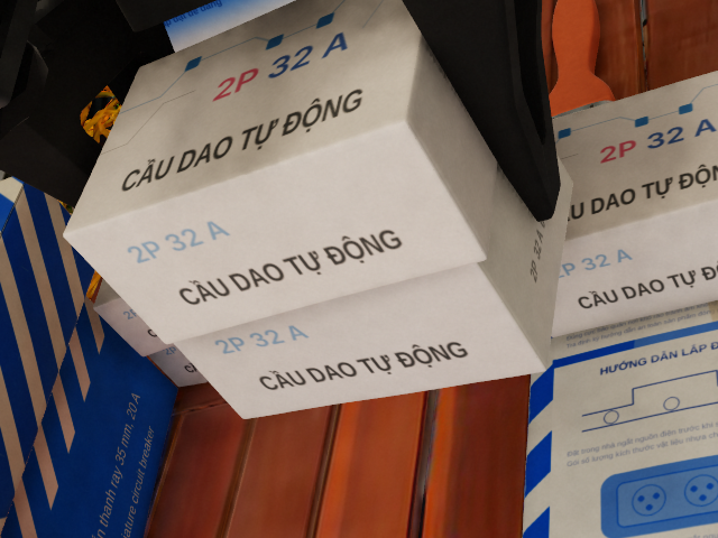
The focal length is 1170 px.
Operator: Which is closest to the camera between the breaker box at (348, 126) and pixel (460, 378)?
A: pixel (460, 378)
B: the breaker box at (348, 126)
Robot: B: the breaker box at (348, 126)
Operator: Which is closest to the camera between pixel (466, 223) and pixel (609, 327)?
A: pixel (609, 327)
B: pixel (466, 223)
Robot: B: pixel (466, 223)
Operator: Which is closest to the camera between pixel (353, 452) and pixel (692, 112)?
A: pixel (692, 112)
B: pixel (353, 452)
Robot: A: pixel (692, 112)
Operator: Which is closest to the camera between pixel (659, 94) and pixel (393, 95)?
A: pixel (393, 95)
B: pixel (659, 94)
Robot: A: pixel (393, 95)
Operator: How distant is the breaker box at (348, 126) from pixel (659, 94)?
A: 10 cm
B: 15 cm
C: 7 cm
Robot: B: 15 cm
Operator: Compute the norm of the vector from pixel (609, 327) to pixel (393, 95).
A: 5 cm
B: 14 cm
C: 3 cm
D: 9 cm
Robot: B: 14 cm
Operator: Please give distance of pixel (460, 378) from pixel (466, 223).
A: 3 cm
B: 5 cm
C: 7 cm
Robot: B: 5 cm
